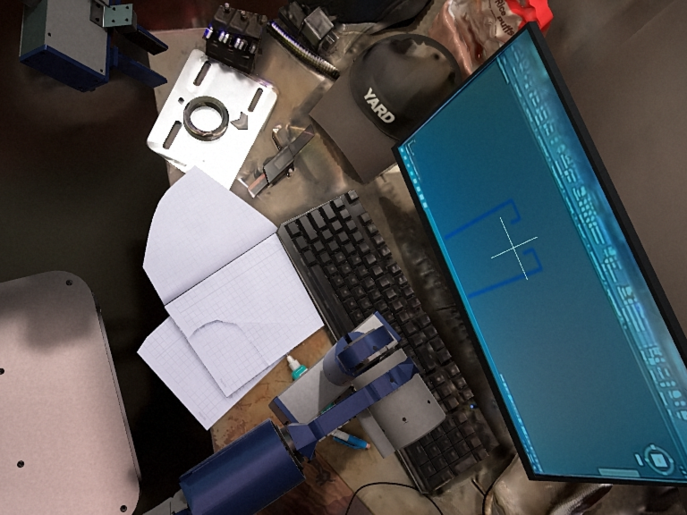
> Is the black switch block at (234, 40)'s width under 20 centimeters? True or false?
true
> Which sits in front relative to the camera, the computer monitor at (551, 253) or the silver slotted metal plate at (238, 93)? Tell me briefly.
The computer monitor is closer.
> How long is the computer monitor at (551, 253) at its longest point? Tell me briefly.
It's about 48.8 centimeters long.
